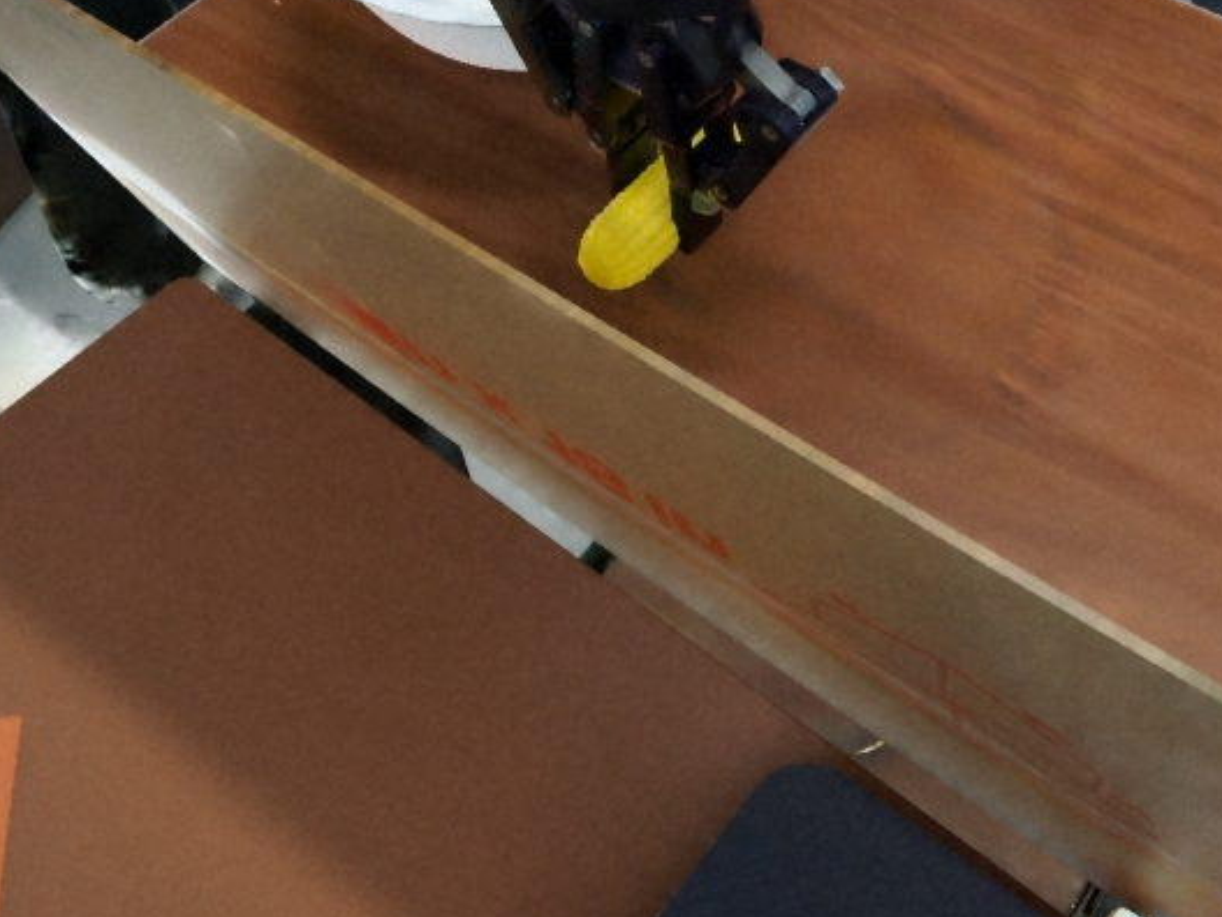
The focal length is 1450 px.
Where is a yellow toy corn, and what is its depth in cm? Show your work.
Position in the image: (626, 246)
Edge pixels: (611, 202), (666, 258)
Apparent span = sqrt((666 - 611)^2 + (258 - 202)^2) = 78 px
Actual span: about 2.9 cm
Depth = focal length * actual span / apparent span = 1450 * 2.9 / 78 = 53.9 cm
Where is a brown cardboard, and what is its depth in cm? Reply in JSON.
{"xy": [343, 241], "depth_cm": 45.1}
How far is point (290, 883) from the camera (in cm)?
54.9
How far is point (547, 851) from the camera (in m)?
0.555
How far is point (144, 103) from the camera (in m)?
0.465
